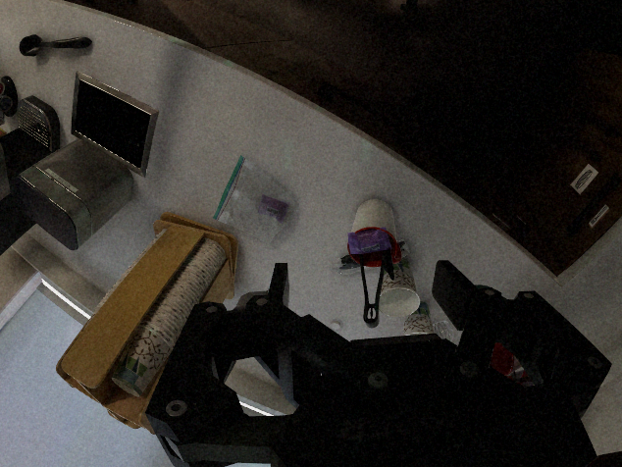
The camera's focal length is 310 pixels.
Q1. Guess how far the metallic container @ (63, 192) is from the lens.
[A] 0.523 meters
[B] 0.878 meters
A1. A

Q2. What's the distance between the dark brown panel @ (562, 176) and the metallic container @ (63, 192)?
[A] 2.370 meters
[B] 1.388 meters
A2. B

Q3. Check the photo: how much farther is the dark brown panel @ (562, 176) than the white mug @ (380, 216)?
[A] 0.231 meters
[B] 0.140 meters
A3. A

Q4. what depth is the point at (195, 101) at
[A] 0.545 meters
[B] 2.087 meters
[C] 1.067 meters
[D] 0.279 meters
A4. A

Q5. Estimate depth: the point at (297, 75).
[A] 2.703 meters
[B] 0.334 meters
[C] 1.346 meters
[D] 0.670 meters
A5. D

